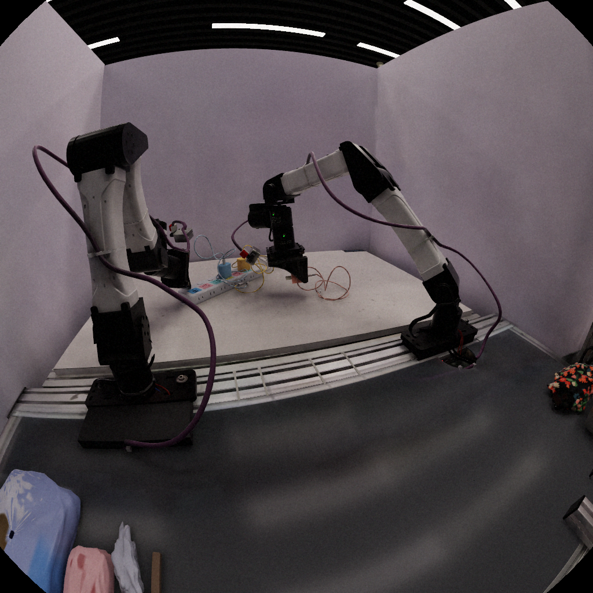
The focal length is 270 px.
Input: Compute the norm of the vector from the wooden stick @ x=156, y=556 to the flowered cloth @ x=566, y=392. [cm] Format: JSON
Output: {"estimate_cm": 66.9}
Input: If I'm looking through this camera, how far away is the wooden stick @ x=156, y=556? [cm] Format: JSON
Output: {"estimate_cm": 15.2}
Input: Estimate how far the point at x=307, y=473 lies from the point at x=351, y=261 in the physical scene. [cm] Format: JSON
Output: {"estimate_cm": 91.7}
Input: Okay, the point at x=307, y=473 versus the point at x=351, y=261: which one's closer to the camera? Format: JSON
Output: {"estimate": "point at x=307, y=473"}
